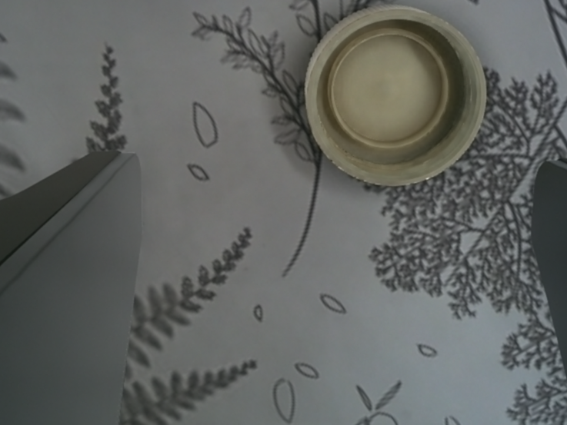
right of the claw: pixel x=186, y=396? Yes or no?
No.

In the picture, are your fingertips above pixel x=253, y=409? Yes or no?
Yes.

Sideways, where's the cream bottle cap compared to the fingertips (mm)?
right 9

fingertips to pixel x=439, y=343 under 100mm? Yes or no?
Yes.

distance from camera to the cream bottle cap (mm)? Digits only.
156

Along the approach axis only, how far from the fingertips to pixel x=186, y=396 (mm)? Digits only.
49

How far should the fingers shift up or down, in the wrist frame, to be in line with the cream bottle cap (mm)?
up 19

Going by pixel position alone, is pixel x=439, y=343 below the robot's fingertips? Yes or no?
Yes.

